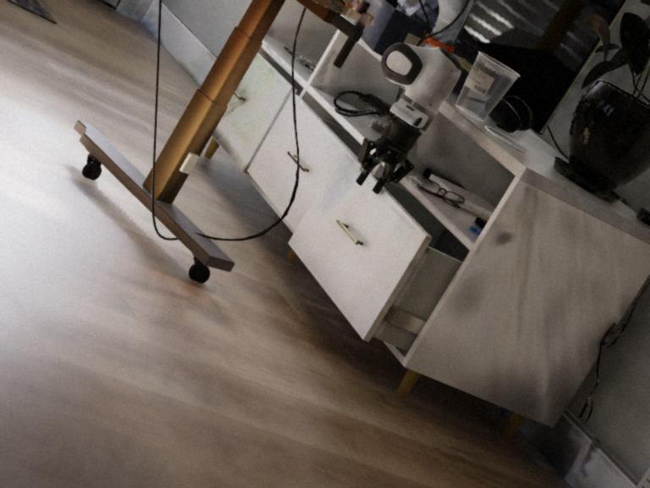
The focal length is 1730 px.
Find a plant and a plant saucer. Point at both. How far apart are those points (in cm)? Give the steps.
Plant: pixel (606, 138), depth ≈ 392.2 cm
Plant saucer: pixel (561, 167), depth ≈ 399.6 cm
Difference across the image ≈ 11.0 cm
Depth difference = 399.6 − 392.2 = 7.4 cm
Straight-line distance = √(difference across the image² + depth difference²) = √(11.0² + 7.4²) = 13.3 cm
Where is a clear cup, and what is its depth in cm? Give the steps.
Position in the image: (487, 92)
Edge pixels: (466, 78), (501, 98)
Span in pixels = √((501 − 466)² + (98 − 78)²) = 40 px
Actual span ≈ 9.6 cm
Depth = focal length × actual span / span in pixels = 1730 × 9.6 / 40 = 415.2 cm
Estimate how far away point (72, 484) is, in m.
2.58
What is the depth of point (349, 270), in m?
3.98
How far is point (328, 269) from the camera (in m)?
4.05
